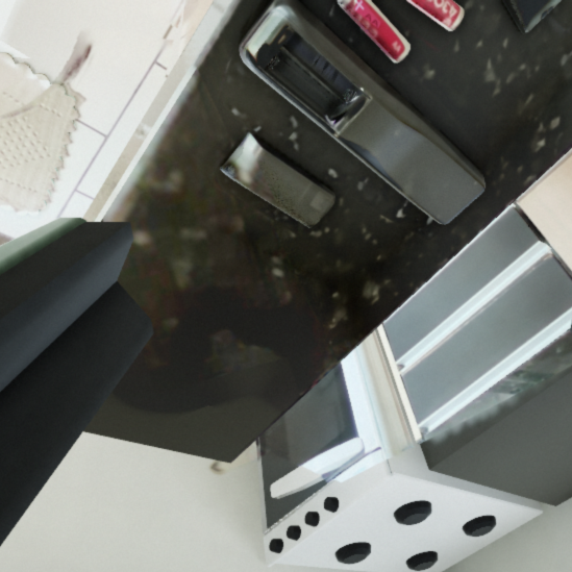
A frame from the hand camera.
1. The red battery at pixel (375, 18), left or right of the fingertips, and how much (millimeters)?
Right 10 millimeters.
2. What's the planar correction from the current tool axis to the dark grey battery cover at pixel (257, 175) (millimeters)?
Left 69 millimeters, then down 40 millimeters.
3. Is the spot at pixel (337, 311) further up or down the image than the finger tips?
Down.
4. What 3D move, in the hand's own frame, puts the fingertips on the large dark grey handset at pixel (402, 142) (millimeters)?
Right 30 millimeters, then down 19 millimeters, then forward 254 millimeters.
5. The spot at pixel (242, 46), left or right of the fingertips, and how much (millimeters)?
Left 67 millimeters.
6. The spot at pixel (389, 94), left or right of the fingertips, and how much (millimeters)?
Right 20 millimeters.
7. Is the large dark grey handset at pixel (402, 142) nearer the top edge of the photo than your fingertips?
Yes.
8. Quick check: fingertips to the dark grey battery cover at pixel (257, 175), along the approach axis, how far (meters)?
0.252 meters.
